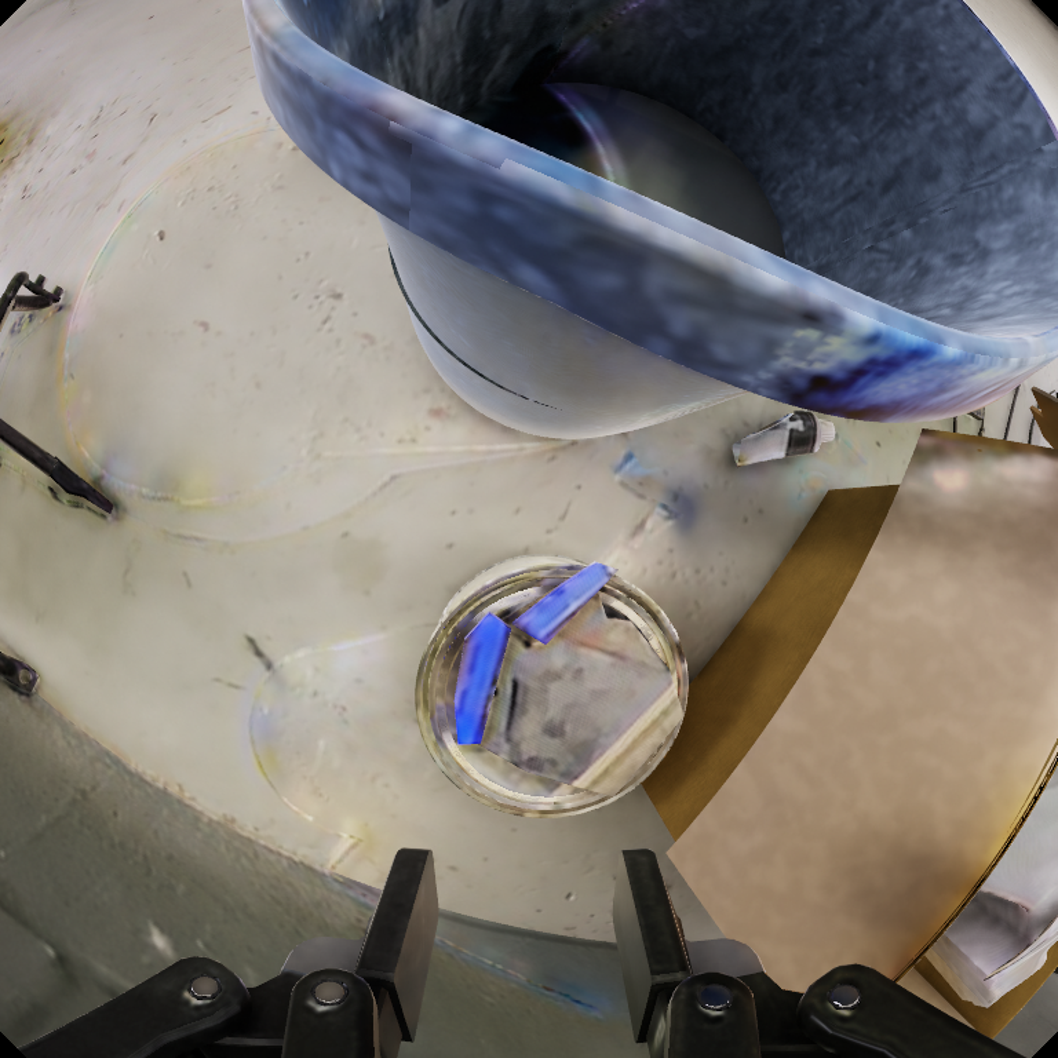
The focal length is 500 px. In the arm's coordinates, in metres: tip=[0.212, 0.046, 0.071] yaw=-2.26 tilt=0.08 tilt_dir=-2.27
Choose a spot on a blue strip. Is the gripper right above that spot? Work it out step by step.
Blue strip: pixel (470, 714)
Spot straight below the gripper: (501, 667)
Error right in the image ≈ -0.017 m
Error up in the image ≈ -0.025 m
Image right, in the arm's axes = (cos(yaw), sin(yaw)) = (cos(-2.26), sin(-2.26)) = (-0.636, -0.772)
Image up, in the arm's axes = (-sin(yaw), cos(yaw)) = (0.772, -0.636)
Move = error right × image right + error up × image up = -0.017 × (-0.636, -0.772) + (-0.025) × (0.772, -0.636) = (-0.008, 0.029) m
Target = tip + move = (0.212, 0.046) + (-0.008, 0.029) = (0.204, 0.075) m
Distance to move = √((-0.008)² + 0.029²) = 0.030 m
Lined up (within 0.02 m)? 0.030 ≥ 0.02, so no
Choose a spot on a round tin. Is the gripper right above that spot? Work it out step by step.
Round tin: pixel (507, 577)
Spot straight below the gripper: (501, 667)
Error right in the image ≈ 0.004 m
Error up in the image ≈ 0.046 m
Image right, in the arm's axes = (cos(yaw), sin(yaw)) = (cos(-2.26), sin(-2.26)) = (-0.636, -0.772)
Image up, in the arm's axes = (-sin(yaw), cos(yaw)) = (0.772, -0.636)
Move = error right × image right + error up × image up = 0.004 × (-0.636, -0.772) + 0.046 × (0.772, -0.636) = (0.033, -0.032) m
Target = tip + move = (0.212, 0.046) + (0.033, -0.032) = (0.245, 0.014) m
Distance to move = √(0.033² + (-0.032)²) = 0.046 m
Lined up (within 0.02 m)? 0.046 ≥ 0.02, so no
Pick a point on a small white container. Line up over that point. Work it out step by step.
Small white container: pixel (780, 436)
Spot straight below the gripper: (501, 667)
Error right in the image ≈ 0.208 m
Error up in the image ≈ 0.139 m
Image right, in the arm's axes = (cos(yaw), sin(yaw)) = (cos(-2.26), sin(-2.26)) = (-0.636, -0.772)
Image up, in the arm's axes = (-sin(yaw), cos(yaw)) = (0.772, -0.636)
Move = error right × image right + error up × image up = 0.208 × (-0.636, -0.772) + 0.139 × (0.772, -0.636) = (-0.025, -0.249) m
Target = tip + move = (0.212, 0.046) + (-0.025, -0.249) = (0.187, -0.203) m
Distance to move = √((-0.025)² + (-0.249)²) = 0.250 m
Lined up to begin with (within 0.02 m)? 0.250 ≥ 0.02, so no
